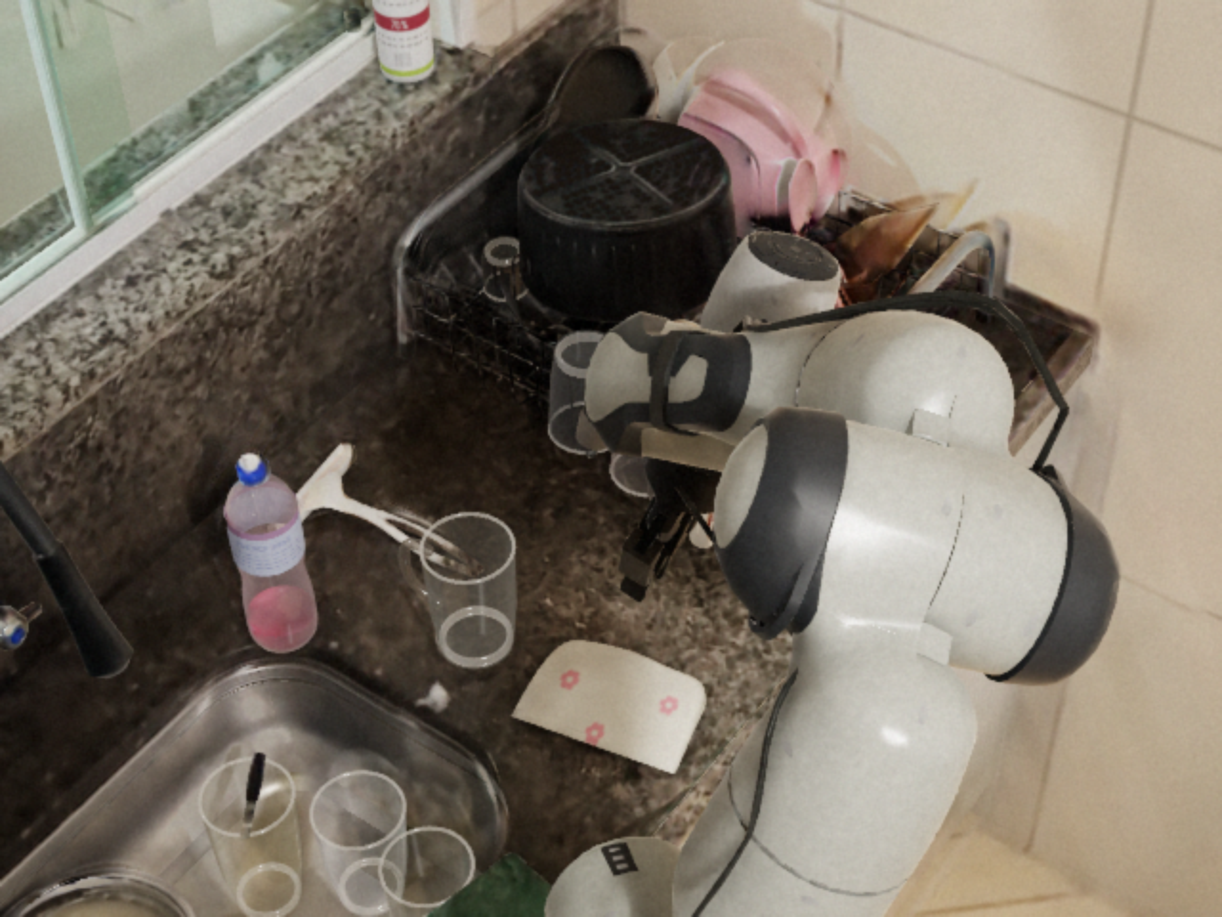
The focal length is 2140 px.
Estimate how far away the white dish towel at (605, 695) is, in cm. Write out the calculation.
Real size ~ 14.8 cm
Opposite edges: (536, 671), (694, 727)
Size in the image = sqrt((694 - 536)**2 + (727 - 671)**2) = 168 px
Depth = focal length * real size / size in the image = 2140 * 14.8 / 168 = 188.5 cm
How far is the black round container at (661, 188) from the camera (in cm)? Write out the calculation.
Real size ~ 20.5 cm
Opposite edges: (517, 225), (734, 215)
Size in the image = sqrt((734 - 517)**2 + (225 - 215)**2) = 217 px
Depth = focal length * real size / size in the image = 2140 * 20.5 / 217 = 202.2 cm
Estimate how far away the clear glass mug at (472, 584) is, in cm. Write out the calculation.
Real size ~ 13.6 cm
Opposite edges: (440, 519), (507, 653)
Size in the image = sqrt((507 - 440)**2 + (653 - 519)**2) = 150 px
Depth = focal length * real size / size in the image = 2140 * 13.6 / 150 = 194.0 cm
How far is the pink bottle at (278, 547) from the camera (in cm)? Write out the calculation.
Real size ~ 6.2 cm
Opposite edges: (233, 556), (305, 542)
Size in the image = sqrt((305 - 233)**2 + (556 - 542)**2) = 73 px
Depth = focal length * real size / size in the image = 2140 * 6.2 / 73 = 181.8 cm
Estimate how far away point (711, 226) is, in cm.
199.7
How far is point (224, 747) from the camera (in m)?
1.921
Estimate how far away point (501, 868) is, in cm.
170.7
